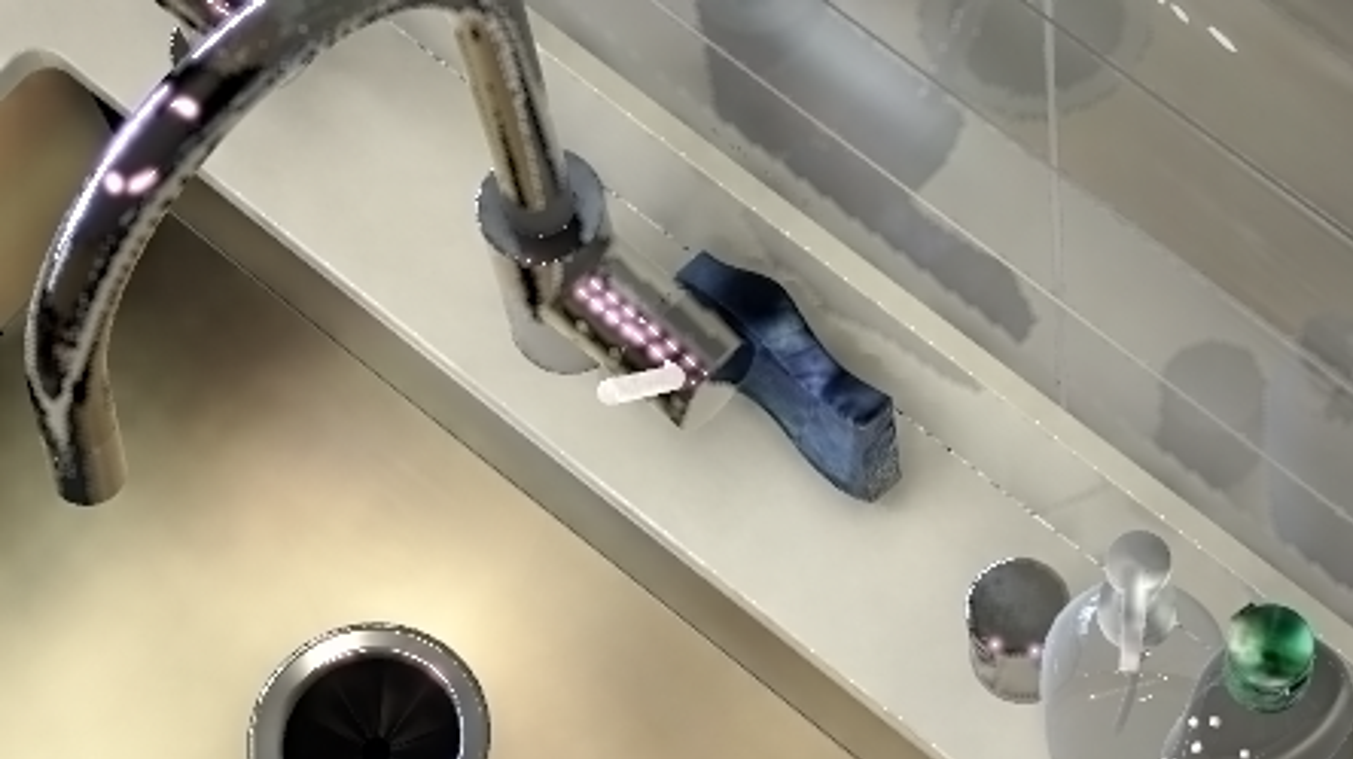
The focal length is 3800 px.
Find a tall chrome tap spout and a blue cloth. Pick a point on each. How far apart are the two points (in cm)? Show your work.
Tall chrome tap spout: at (214, 105), depth ≈ 125.3 cm
Blue cloth: at (845, 440), depth ≈ 155.5 cm
Difference in the image plane ≈ 22.9 cm
Depth difference = 155.5 − 125.3 = 30.2 cm
Total distance = √(difference in the image plane² + depth difference²) = √(22.9² + 30.2²) = 37.9 cm
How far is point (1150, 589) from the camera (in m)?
1.377
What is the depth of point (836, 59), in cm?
136.2
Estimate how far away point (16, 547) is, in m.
1.811
